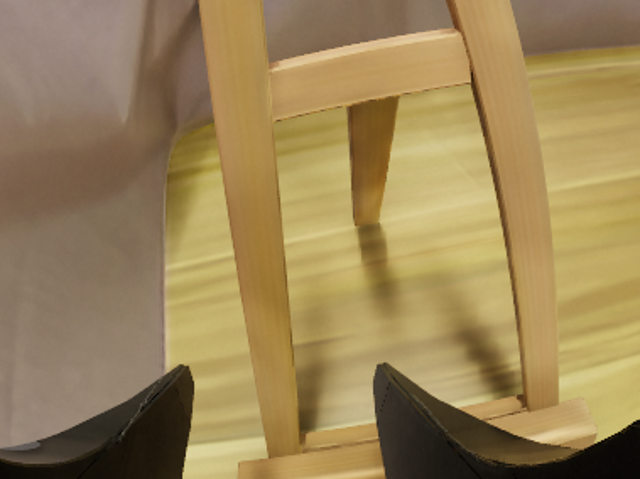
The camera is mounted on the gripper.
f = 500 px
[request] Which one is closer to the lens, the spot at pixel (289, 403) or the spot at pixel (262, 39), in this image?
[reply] the spot at pixel (262, 39)
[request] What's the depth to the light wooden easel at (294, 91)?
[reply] around 5.8 inches
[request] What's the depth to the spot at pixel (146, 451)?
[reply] around 3.8 inches
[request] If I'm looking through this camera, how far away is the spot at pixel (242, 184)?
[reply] around 6.3 inches
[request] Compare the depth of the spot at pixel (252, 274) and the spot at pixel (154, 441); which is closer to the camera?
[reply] the spot at pixel (154, 441)
